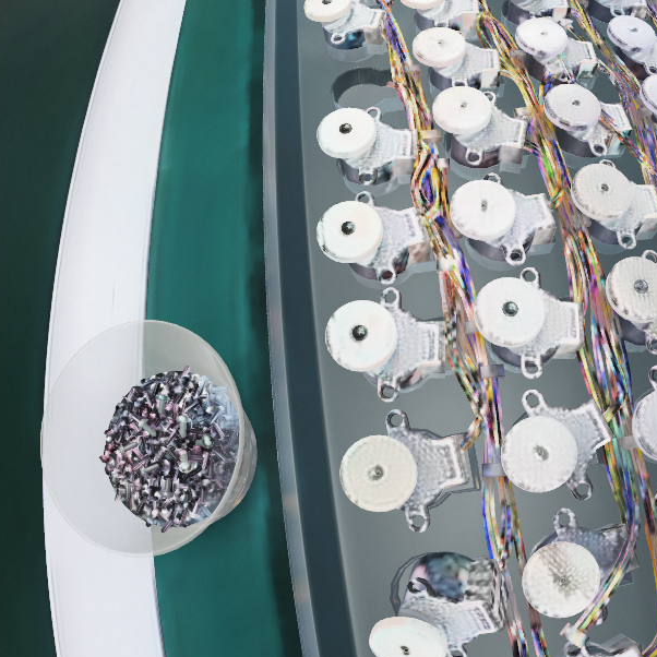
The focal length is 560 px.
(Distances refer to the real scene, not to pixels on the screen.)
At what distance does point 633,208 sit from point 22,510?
0.27 metres

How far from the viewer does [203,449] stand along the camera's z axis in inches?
7.02

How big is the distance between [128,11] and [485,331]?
30.8 centimetres

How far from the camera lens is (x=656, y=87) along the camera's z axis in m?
0.18

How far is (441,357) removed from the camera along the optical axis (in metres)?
0.17

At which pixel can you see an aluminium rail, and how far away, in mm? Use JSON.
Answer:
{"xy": [123, 87], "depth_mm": 278}

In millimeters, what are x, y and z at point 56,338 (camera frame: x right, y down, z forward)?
(-121, 5, 230)

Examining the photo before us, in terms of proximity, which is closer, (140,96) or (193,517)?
(193,517)

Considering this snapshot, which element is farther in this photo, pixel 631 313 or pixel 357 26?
pixel 357 26

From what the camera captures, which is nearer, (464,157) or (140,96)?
(464,157)

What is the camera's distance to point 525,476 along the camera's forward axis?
0.14m

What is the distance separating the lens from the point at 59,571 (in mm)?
195

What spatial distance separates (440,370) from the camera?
0.577ft

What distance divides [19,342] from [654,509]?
0.884 feet

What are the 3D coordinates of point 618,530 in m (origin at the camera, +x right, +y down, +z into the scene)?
(0.083, 0.061, 0.141)

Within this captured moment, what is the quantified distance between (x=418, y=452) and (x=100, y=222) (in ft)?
0.59

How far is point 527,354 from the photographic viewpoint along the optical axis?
165 mm

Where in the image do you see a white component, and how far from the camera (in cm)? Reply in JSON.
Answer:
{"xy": [521, 221], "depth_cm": 18.0}

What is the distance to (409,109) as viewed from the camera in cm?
20.7
